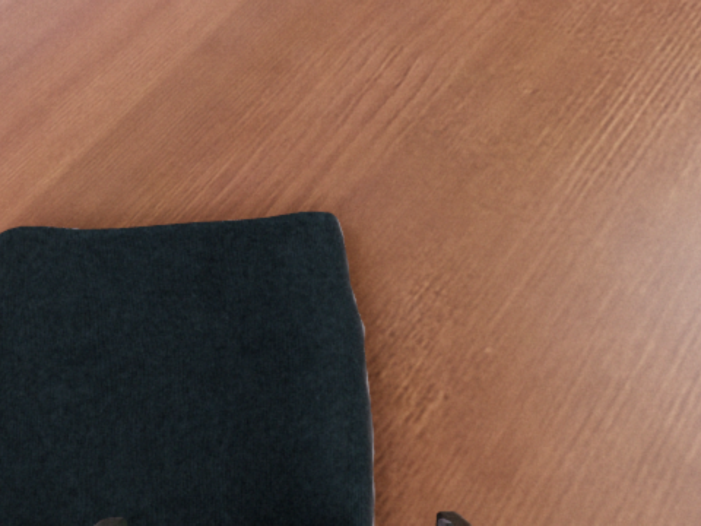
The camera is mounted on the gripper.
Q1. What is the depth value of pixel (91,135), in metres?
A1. 0.185

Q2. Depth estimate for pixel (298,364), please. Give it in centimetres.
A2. 11.9

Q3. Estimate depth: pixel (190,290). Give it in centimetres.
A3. 13.5

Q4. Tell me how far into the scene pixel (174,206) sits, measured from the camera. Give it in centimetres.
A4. 16.6

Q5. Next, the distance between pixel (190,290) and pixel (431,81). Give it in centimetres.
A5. 11.7

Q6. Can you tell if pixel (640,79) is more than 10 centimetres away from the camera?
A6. yep

